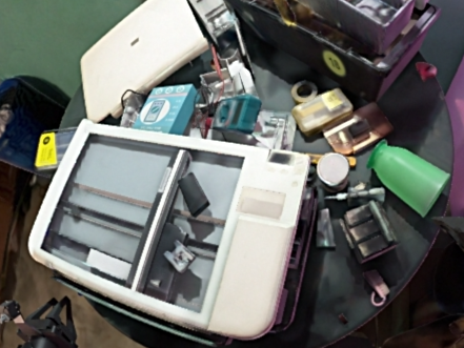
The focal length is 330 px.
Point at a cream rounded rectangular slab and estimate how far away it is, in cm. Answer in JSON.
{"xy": [152, 36], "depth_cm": 70.9}
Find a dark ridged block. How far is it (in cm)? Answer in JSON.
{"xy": [368, 225], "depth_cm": 47.3}
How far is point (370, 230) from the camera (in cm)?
46.9
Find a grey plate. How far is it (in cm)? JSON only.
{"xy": [322, 232], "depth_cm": 54.2}
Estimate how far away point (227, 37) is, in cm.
74.0
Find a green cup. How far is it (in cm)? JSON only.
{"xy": [412, 178], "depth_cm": 48.6}
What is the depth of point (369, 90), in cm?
59.5
